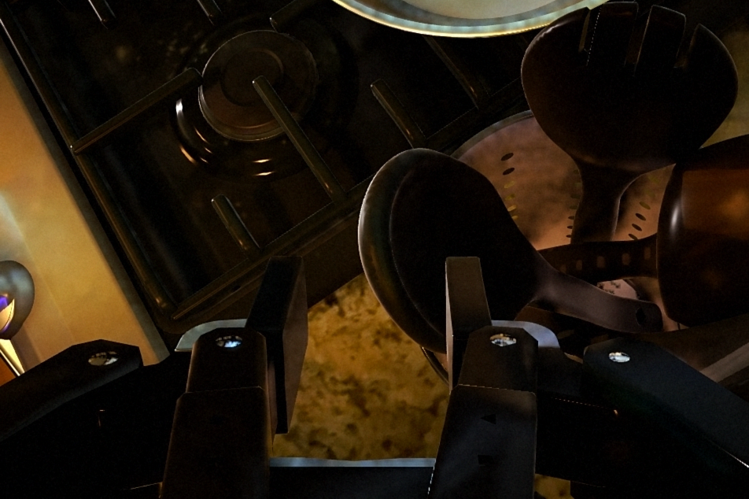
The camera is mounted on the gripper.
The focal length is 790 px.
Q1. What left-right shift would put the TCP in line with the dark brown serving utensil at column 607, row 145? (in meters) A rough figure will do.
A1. right by 0.08 m

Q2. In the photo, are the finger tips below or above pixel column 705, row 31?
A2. below

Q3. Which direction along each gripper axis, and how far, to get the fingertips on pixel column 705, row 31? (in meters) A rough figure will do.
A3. right by 0.09 m / up by 0.05 m / forward by 0.06 m

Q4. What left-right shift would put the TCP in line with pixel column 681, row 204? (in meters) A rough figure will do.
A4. right by 0.10 m

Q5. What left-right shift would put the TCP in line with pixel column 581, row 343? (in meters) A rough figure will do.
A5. right by 0.07 m

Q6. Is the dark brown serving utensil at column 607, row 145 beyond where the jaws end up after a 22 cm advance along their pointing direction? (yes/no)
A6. no

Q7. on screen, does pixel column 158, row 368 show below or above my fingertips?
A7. below

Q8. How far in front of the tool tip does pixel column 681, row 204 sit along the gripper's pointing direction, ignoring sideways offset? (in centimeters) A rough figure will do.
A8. 9 cm

